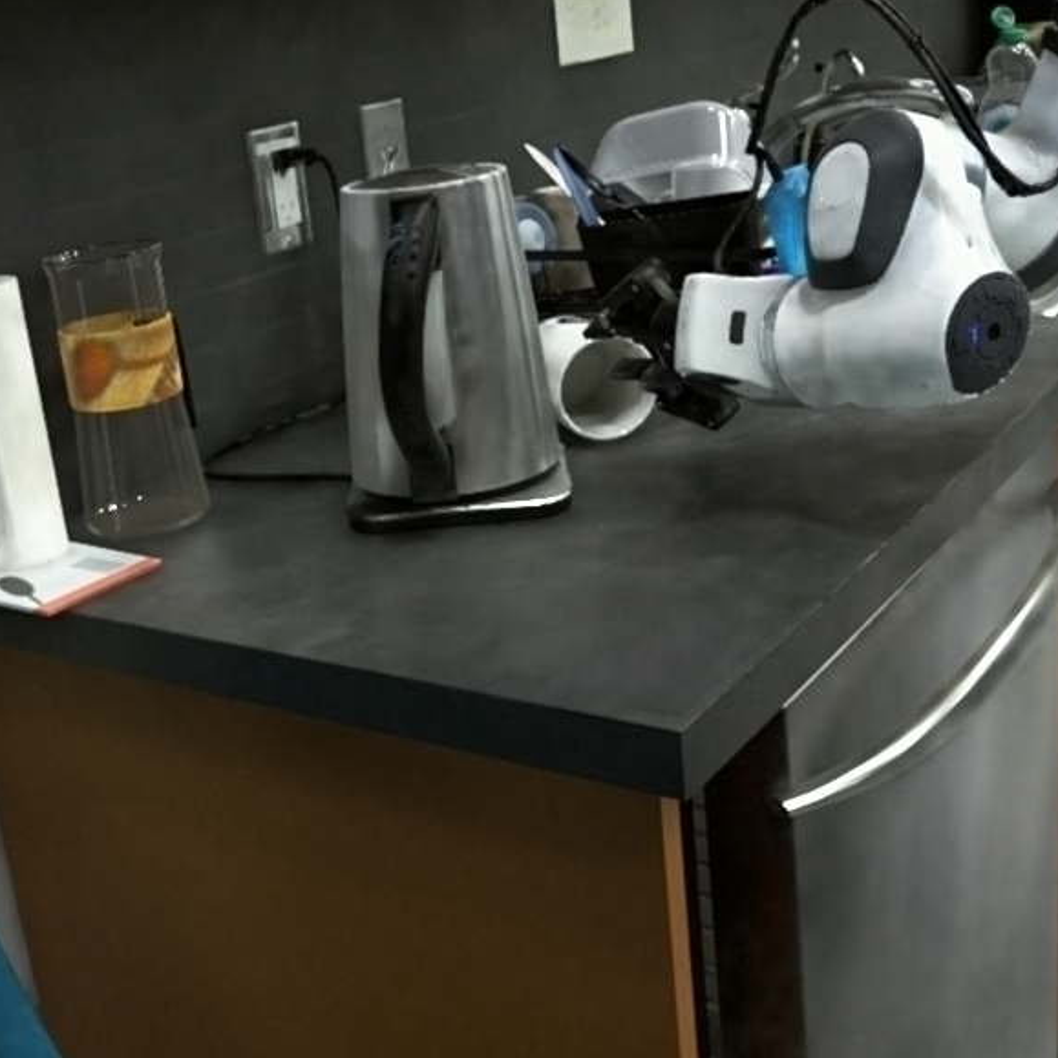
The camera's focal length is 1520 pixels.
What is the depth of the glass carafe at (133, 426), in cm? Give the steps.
Physical span ≈ 22.9 cm
Edge pixels: (102, 243), (152, 535)
Span in the image = sqrt((152 - 102)^2 + (535 - 243)^2) = 296 px
Depth = focal length * physical span / span in the image = 1520 * 22.9 / 296 = 117.6 cm
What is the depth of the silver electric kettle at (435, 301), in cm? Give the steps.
Physical span ≈ 23.6 cm
Edge pixels: (419, 166), (461, 503)
Span in the image = sqrt((461 - 419)^2 + (503 - 166)^2) = 340 px
Depth = focal length * physical span / span in the image = 1520 * 23.6 / 340 = 105.5 cm
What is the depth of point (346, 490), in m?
1.200
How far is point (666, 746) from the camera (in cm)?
75.6
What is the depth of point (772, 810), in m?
0.869
